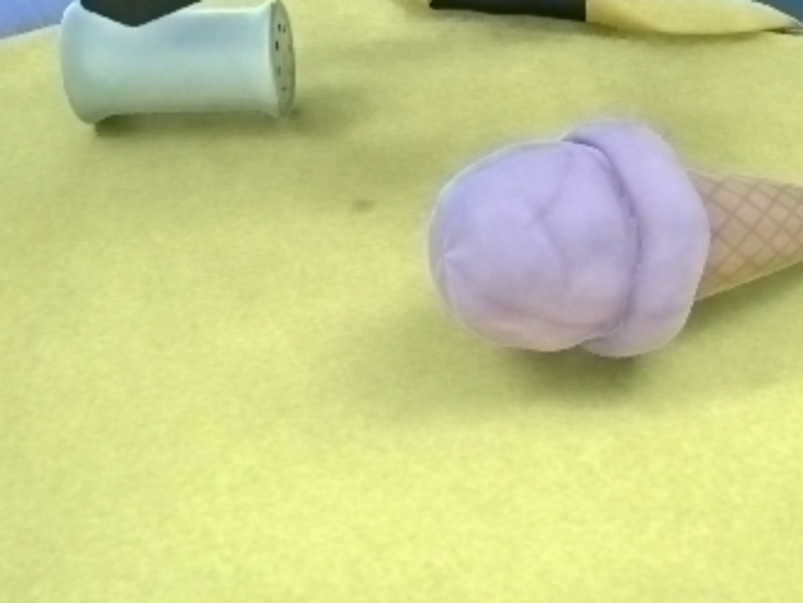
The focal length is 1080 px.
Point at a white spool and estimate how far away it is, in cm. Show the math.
Location: (89, 54)
Opposite edges: (59, 62), (295, 59)
Size in the image = √((295 − 59)² + (62 − 59)²) = 236 px
Physical size ≈ 5.5 cm
Distance = focal length × physical size ÷ size in the image = 1080 × 5.5 ÷ 236 = 25.2 cm
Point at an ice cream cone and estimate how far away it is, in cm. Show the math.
Location: (606, 206)
Opposite edges: (654, 129), (654, 349)
Size in the image = 349 − 129 = 220 px
Physical size ≈ 3.6 cm
Distance = focal length × physical size ÷ size in the image = 1080 × 3.6 ÷ 220 = 17.7 cm
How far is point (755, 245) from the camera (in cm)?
19.2
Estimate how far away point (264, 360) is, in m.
0.20
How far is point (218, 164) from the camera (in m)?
0.26
